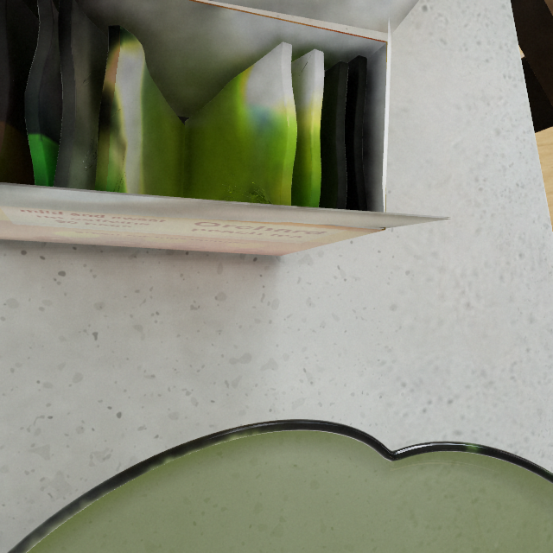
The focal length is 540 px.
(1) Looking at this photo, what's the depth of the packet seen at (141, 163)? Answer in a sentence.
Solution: Along the camera's viewing axis, the packet seen at (141, 163) is 217 millimetres out.
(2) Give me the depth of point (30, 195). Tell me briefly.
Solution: Measured from the camera, point (30, 195) is 127 millimetres away.
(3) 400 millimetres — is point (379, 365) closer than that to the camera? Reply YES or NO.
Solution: YES
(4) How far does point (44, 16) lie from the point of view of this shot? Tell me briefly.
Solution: Measured from the camera, point (44, 16) is 162 millimetres away.
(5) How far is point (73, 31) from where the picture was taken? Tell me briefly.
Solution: Point (73, 31) sits 167 millimetres from the camera.
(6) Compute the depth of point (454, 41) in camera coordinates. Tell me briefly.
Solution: The image puts point (454, 41) at a depth of 337 millimetres.
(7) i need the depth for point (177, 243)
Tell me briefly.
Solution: Looking through the camera, point (177, 243) is about 244 millimetres away.
